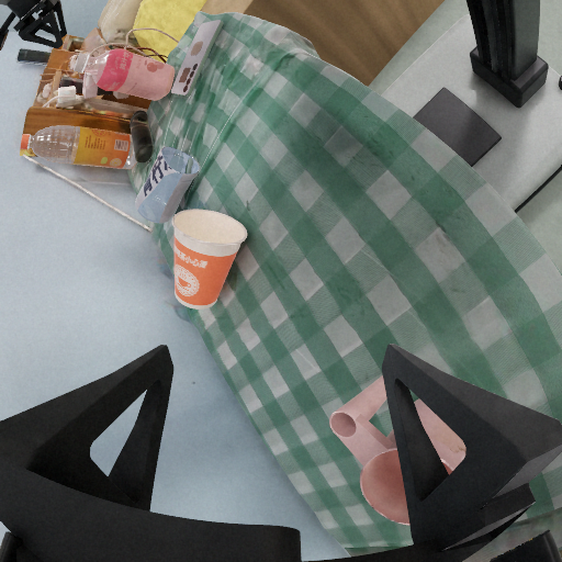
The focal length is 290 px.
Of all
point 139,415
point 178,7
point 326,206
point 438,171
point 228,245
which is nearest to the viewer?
point 139,415

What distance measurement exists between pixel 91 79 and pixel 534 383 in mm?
825

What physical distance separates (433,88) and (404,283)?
65.5 centimetres

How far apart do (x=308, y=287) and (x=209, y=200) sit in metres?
0.211

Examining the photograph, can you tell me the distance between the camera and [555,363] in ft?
0.504

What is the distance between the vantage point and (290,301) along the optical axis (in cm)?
32.7

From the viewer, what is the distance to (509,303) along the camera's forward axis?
18.2cm

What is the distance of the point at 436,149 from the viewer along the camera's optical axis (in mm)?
210

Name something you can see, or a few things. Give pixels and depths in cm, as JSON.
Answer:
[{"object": "white rectangular slab", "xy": [197, 54], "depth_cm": 40.6}, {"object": "plastic cup", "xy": [168, 198], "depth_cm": 40.8}, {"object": "clear bottle", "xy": [44, 142], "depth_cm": 39.4}, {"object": "orange paper cup", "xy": [201, 282], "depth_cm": 34.1}, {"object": "black cylinder", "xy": [145, 144], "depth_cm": 49.6}, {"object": "pink drink bottle", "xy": [114, 75], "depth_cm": 37.7}]

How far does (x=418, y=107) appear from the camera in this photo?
0.597 meters

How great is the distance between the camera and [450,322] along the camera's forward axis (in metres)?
0.217

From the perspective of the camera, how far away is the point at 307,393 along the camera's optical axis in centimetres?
32.2

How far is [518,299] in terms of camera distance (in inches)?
6.96

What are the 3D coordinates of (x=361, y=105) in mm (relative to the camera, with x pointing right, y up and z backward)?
(81, 176, -248)

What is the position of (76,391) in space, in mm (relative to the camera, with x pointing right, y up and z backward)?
(-57, -31, -63)

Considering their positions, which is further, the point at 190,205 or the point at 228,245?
the point at 190,205

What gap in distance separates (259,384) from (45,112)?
67.8 centimetres

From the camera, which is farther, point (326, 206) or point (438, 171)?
point (326, 206)
